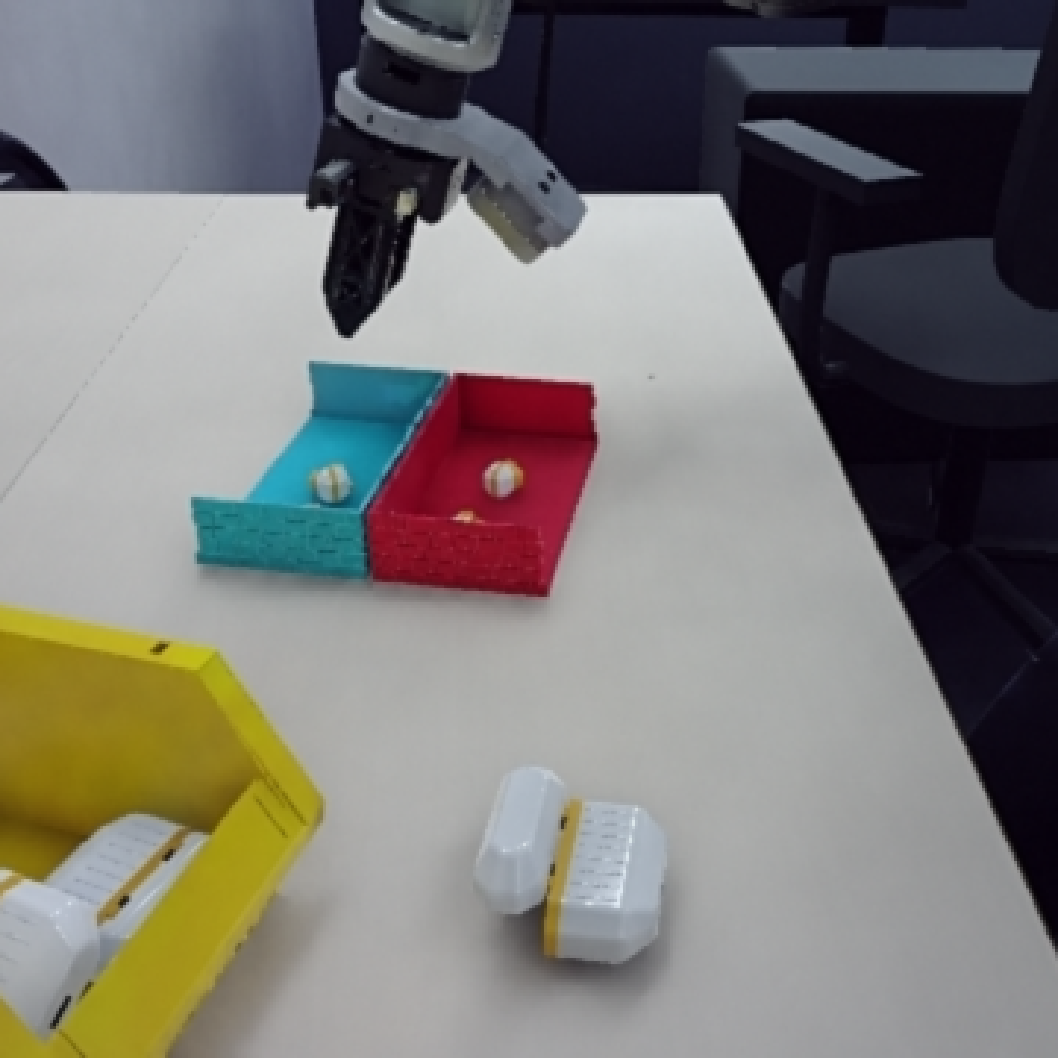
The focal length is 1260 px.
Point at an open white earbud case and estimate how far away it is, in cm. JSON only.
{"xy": [601, 924], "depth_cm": 35.2}
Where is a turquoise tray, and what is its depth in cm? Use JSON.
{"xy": [271, 518], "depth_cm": 52.3}
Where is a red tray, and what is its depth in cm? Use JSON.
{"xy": [559, 448], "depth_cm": 63.8}
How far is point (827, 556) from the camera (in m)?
0.559
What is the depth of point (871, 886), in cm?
39.2
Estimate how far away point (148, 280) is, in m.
0.839
